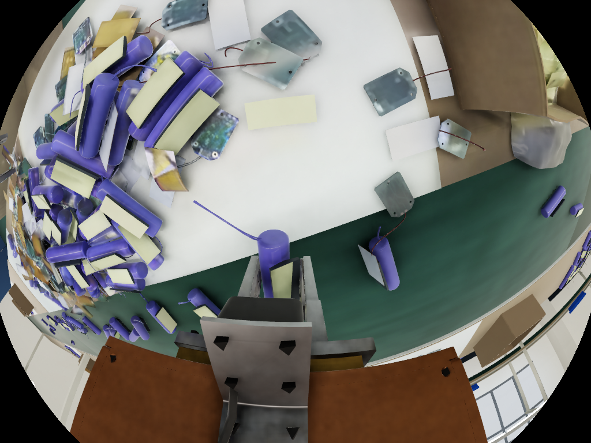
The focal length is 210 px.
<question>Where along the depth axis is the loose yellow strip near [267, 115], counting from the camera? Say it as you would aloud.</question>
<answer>One hundred twenty-five millimetres.</answer>
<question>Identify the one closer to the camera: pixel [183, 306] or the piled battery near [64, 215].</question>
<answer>The piled battery near [64, 215].</answer>
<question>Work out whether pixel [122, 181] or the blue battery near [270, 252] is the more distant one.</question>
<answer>Pixel [122, 181].</answer>
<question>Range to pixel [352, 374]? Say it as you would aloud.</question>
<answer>Sixty millimetres.</answer>
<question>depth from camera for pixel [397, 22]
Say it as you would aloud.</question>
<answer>Eighty-seven millimetres.</answer>
